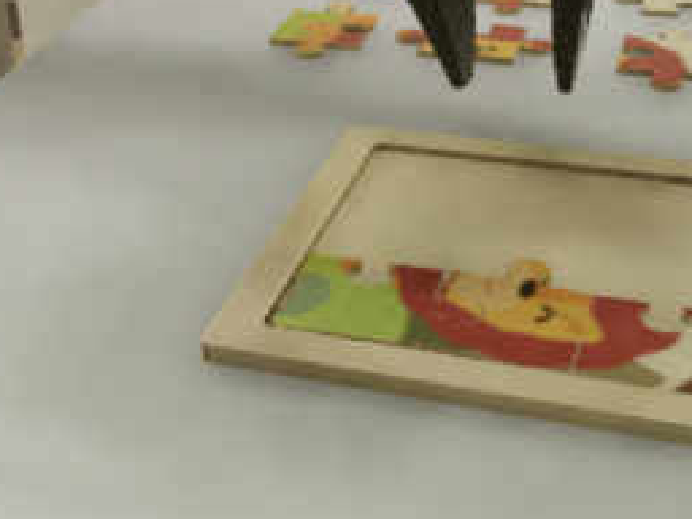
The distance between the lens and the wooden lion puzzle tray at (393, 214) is 29 cm.
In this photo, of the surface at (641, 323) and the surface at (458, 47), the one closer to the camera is the surface at (641, 323).
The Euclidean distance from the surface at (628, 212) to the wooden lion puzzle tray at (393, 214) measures 5 cm.
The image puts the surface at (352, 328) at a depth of 25 cm.
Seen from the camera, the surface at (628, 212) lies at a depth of 30 cm.
